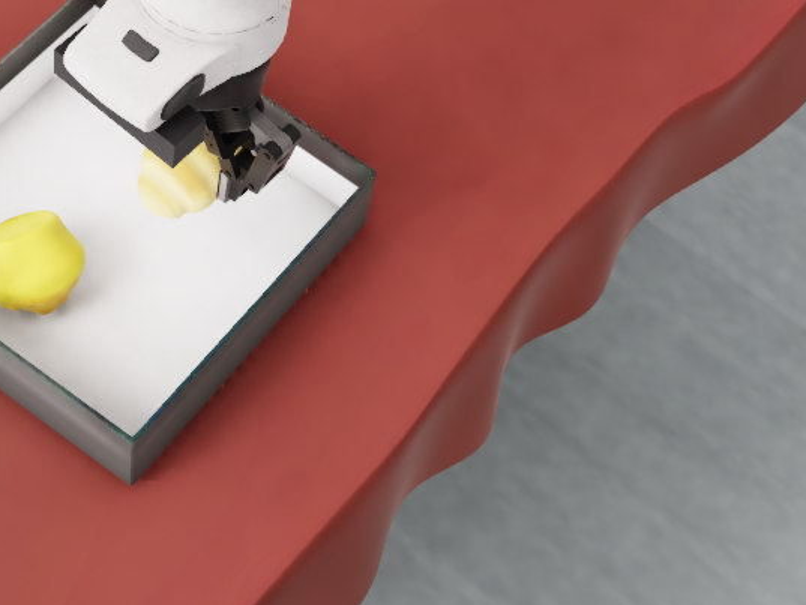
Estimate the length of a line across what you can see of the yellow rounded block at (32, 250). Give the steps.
True span ≈ 6.6 cm
Edges: (32, 212), (32, 311)
Span in the image = 311 - 212 = 99 px
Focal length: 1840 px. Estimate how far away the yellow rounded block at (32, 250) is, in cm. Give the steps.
Depth = focal length · true span / span in the image = 1840 · 6.6 / 99 = 122.7 cm
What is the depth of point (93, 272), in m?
1.263
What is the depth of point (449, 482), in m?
2.034
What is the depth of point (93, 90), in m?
1.003
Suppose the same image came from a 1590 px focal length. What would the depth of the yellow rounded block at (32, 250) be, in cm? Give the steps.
Depth = focal length · true span / span in the image = 1590 · 6.6 / 99 = 106.0 cm
